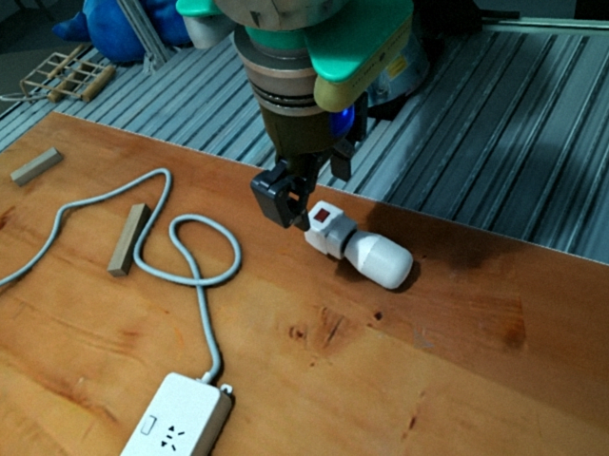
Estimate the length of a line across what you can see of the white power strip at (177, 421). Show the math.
Real size ≈ 7.7 cm
Edges: (149, 405), (213, 442)
Size in the image = √((213 − 149)² + (442 − 405)²) = 74 px
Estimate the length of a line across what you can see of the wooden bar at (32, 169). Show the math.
Real size ≈ 9.2 cm
Edges: (14, 181), (58, 153)
Size in the image = √((58 − 14)² + (181 − 153)²) = 52 px
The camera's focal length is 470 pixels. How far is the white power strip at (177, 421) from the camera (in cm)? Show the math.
Distance = focal length × real size / size in the image = 470 × 7.7 / 74 = 48.9 cm
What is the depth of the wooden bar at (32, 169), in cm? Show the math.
Distance = focal length × real size / size in the image = 470 × 9.2 / 52 = 83.2 cm
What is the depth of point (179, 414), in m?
0.463
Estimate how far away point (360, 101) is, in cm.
42.3
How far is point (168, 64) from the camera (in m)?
1.037
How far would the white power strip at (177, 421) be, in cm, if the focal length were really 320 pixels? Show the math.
Distance = focal length × real size / size in the image = 320 × 7.7 / 74 = 33.3 cm
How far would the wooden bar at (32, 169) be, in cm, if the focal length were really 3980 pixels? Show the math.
Distance = focal length × real size / size in the image = 3980 × 9.2 / 52 = 704.2 cm
